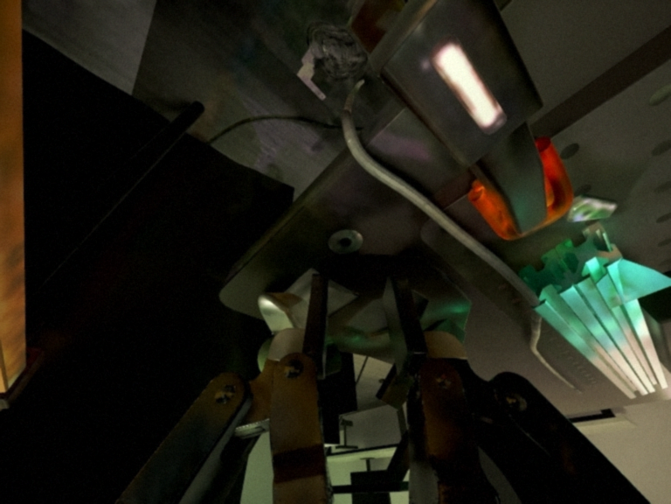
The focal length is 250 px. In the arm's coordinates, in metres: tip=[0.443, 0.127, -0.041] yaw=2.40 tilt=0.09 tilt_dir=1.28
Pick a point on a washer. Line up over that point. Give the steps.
Washer: pixel (357, 237)
Where the gripper would land: (352, 237)
Gap right in the picture ≈ 0.003 m
Gap up in the picture ≈ 0.000 m
Picture right, in the arm's axes = (cos(yaw), sin(yaw)) = (cos(2.40), sin(2.40)) = (-0.737, 0.675)
Picture up, in the arm's axes = (-sin(yaw), cos(yaw)) = (-0.675, -0.737)
Move = gap right * picture right + gap up * picture up = 0.003 * (-0.737, 0.675) + 0.000 * (-0.675, -0.737) = (-0.002, 0.002) m
Goal = tip + move = (0.443, 0.127) + (-0.002, 0.002) = (0.441, 0.129) m
Length of the move = sqrt((-0.002)^2 + 0.002^2) = 0.003 m
Lined up to begin with (within 0.02 m)? 0.003 < 0.02, so yes
